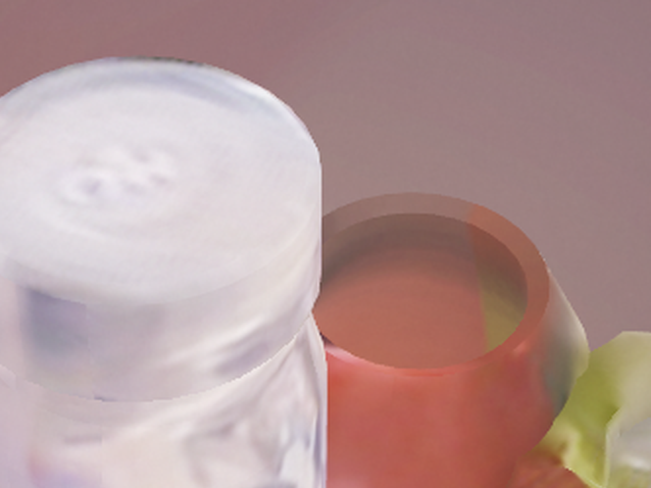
Query: Based on this photo, what's the distance between the clear jar at pixel [148, 469] and pixel [563, 418]? Reply in plain English.
Result: About 15.3 cm, straight-line.
Query: Based on this photo, what's the distance between pixel [128, 224] and pixel [210, 196]? Reply in plain English.
Result: About 1.9 cm, straight-line.
Query: Based on this photo, what's the distance between pixel [110, 473] and pixel [163, 165]? Reply in plain English.
Result: About 7.0 cm, straight-line.
Query: Based on this photo, what's the distance between pixel [285, 332] and pixel [295, 314]? Reply in plain English.
Result: About 0.4 cm, straight-line.
Query: What is the depth value of the clear jar at pixel [148, 469]? Reply in plain English.
Result: Its depth is about 54.9 cm.
Query: Give me the depth of pixel [563, 418]. Reply in plain English.
Result: 66.3 cm from the camera.
Query: Compute the depth of pixel [110, 473] in camera coordinates. Reply in plain English.
Result: Pixel [110, 473] sits about 55.0 cm away.
Query: Estimate how far from the lens pixel [295, 314] is. Reply in plain English.
Result: It's about 54.4 cm away.
